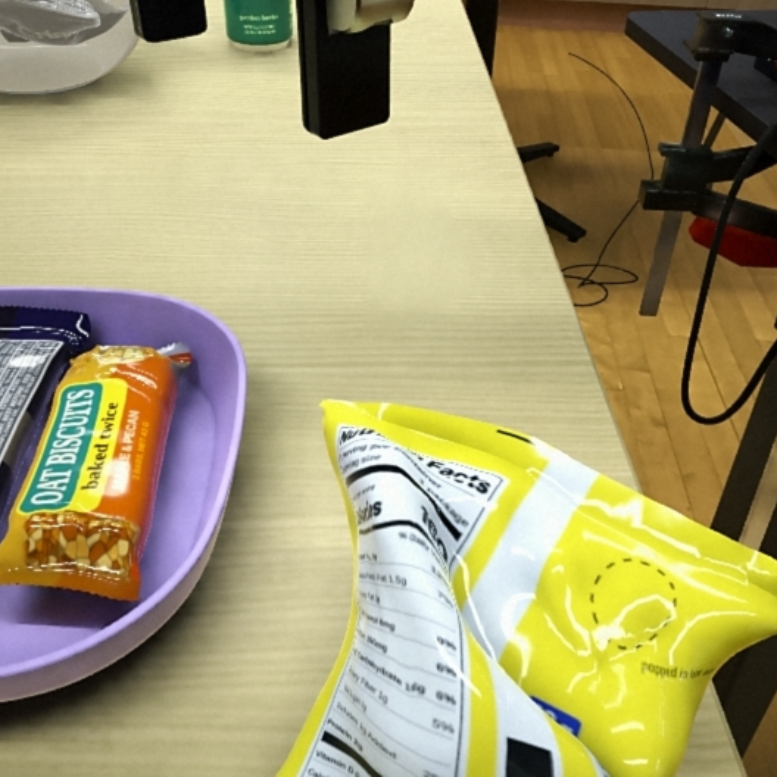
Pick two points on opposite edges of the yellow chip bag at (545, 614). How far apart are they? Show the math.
Physical span ≈ 9.0 cm
Edge pixels: (353, 592), (760, 640)
Span in the image = √((760 − 353)² + (640 − 592)²) = 410 px
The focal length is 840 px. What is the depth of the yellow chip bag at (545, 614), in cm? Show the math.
Distance = focal length × physical span / span in the image = 840 × 9.0 / 410 = 18.4 cm
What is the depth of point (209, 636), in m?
0.258
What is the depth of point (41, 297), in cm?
35.3
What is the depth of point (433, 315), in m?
0.401
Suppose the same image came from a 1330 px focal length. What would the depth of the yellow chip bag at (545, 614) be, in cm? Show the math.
Distance = focal length × physical span / span in the image = 1330 × 9.0 / 410 = 29.2 cm
